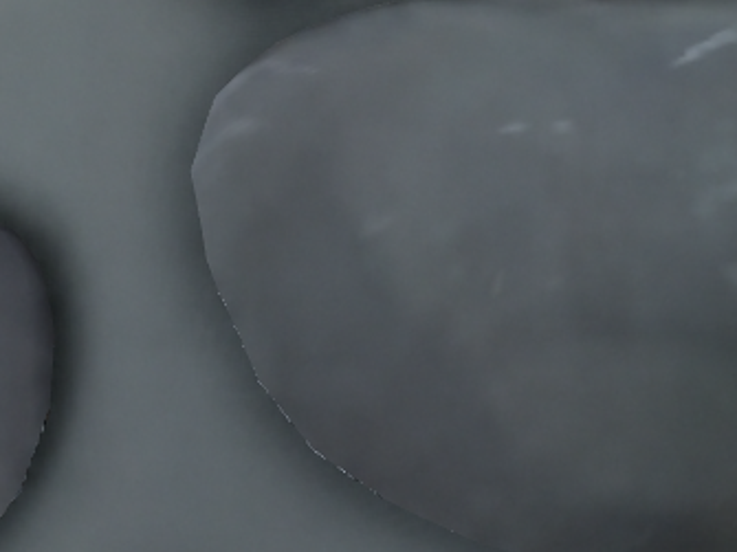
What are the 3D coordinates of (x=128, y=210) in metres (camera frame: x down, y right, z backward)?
(-0.007, -0.027, -0.144)

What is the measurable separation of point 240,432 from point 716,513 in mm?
52

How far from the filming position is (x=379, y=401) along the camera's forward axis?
14.0 cm

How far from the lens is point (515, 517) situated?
141 millimetres

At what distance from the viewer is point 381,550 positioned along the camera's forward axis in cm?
14.4

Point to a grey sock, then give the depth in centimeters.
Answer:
(529, 324), 14.1 centimeters

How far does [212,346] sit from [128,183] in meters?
0.020

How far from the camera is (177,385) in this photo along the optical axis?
14.4cm

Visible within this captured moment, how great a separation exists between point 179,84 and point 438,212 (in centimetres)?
3.2

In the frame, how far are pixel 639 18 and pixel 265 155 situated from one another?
4.2 cm

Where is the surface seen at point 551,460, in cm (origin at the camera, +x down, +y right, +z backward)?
(2.0, 2.0, -14.1)

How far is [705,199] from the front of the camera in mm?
139

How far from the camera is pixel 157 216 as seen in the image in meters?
0.144

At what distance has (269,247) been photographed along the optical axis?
140mm

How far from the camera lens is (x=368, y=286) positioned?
141mm
